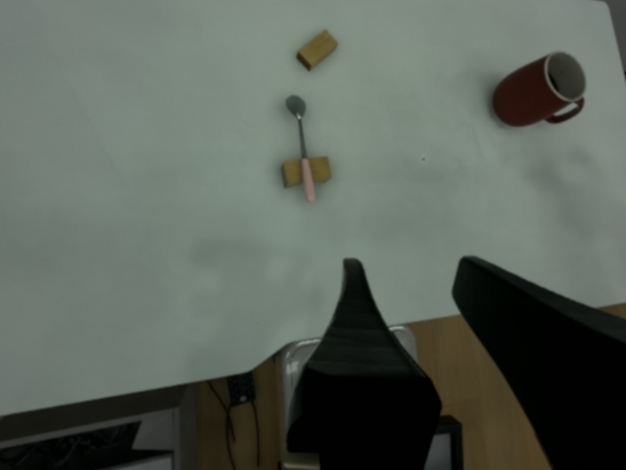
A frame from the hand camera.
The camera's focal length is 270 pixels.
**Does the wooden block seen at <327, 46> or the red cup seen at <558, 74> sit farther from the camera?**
red cup

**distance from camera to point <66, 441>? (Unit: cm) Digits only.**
71

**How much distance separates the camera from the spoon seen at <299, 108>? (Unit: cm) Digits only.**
32

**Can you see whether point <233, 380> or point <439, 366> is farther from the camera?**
point <439, 366>

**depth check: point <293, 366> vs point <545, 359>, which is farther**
point <293, 366>

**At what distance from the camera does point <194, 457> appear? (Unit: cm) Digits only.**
95

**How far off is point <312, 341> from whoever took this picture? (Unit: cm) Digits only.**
75

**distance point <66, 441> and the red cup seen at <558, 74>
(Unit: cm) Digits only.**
132

